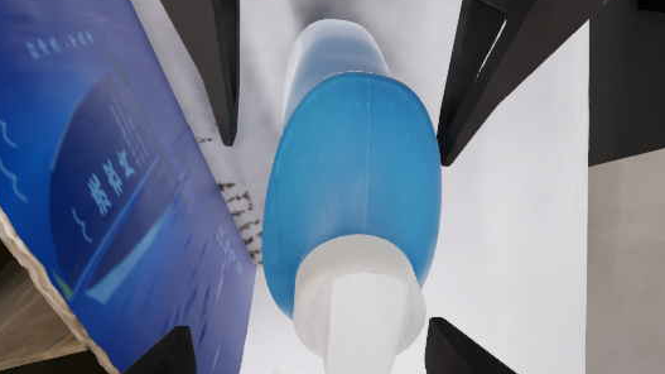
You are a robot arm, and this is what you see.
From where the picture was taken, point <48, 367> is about twenty-three centimetres away.
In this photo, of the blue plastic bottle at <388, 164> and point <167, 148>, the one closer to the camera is the blue plastic bottle at <388, 164>.
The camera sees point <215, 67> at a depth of fourteen centimetres.
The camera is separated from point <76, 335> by fourteen centimetres.
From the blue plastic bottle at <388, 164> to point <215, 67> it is seven centimetres.
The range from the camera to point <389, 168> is twelve centimetres.
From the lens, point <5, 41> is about fourteen centimetres away.
